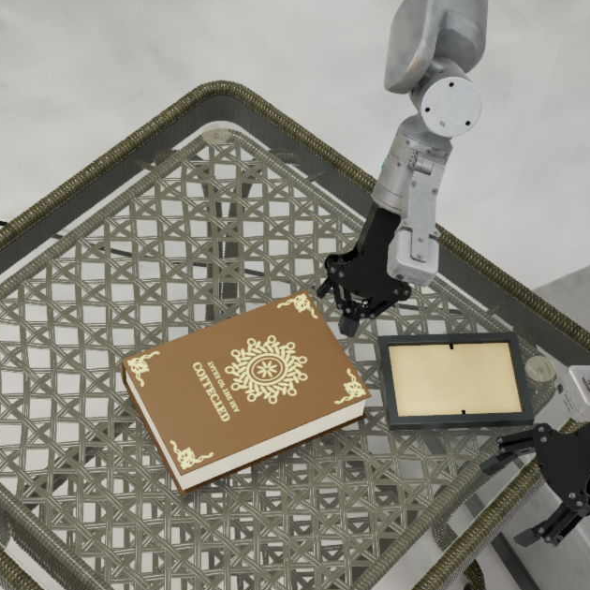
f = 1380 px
* **depth to the surface at x=562, y=561 (meters):** 1.86
* **camera depth of the thick brown book at x=234, y=420 (meters):** 1.40
* **the surface at x=555, y=566 camera distance (meters):** 1.88
* **estimated depth of the surface at x=532, y=411 (meters):** 1.47
